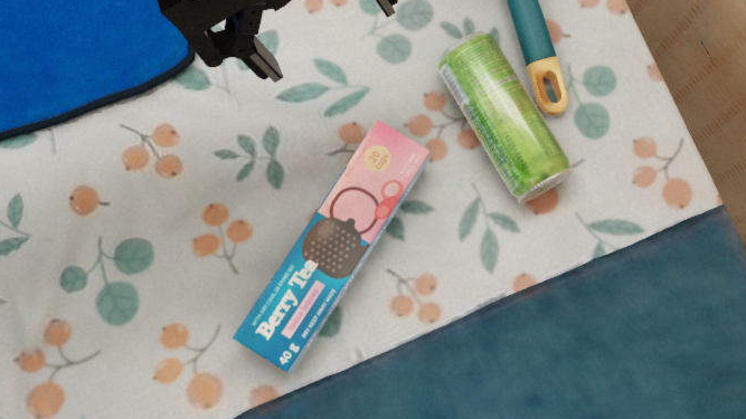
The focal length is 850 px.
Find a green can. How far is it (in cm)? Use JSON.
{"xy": [500, 111], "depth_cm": 70.6}
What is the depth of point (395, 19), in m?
0.77
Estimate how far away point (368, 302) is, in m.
0.71
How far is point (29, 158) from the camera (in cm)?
70.2
